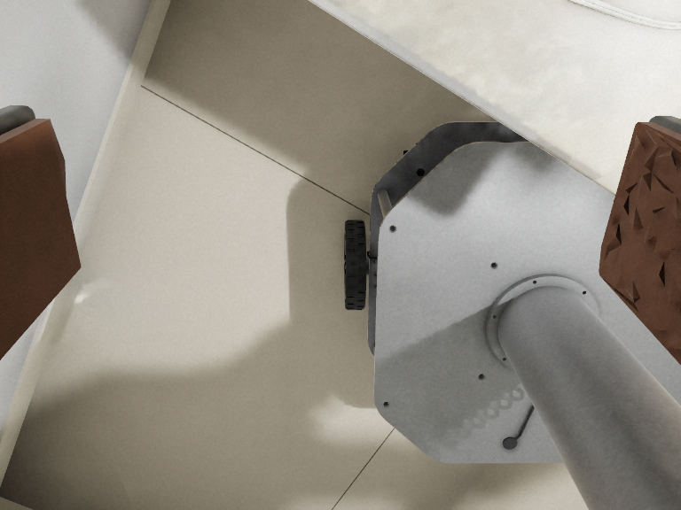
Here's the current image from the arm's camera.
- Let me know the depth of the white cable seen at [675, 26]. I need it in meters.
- It's 0.4 m away.
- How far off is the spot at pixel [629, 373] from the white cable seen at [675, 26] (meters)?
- My estimate is 0.5 m.
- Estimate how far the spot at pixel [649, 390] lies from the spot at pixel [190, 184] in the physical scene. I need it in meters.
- Best guess: 1.0 m.
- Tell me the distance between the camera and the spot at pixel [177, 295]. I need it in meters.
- 1.4 m.
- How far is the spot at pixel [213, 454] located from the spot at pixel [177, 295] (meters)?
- It comes to 0.5 m.
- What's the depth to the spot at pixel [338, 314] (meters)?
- It's roughly 1.4 m from the lens.
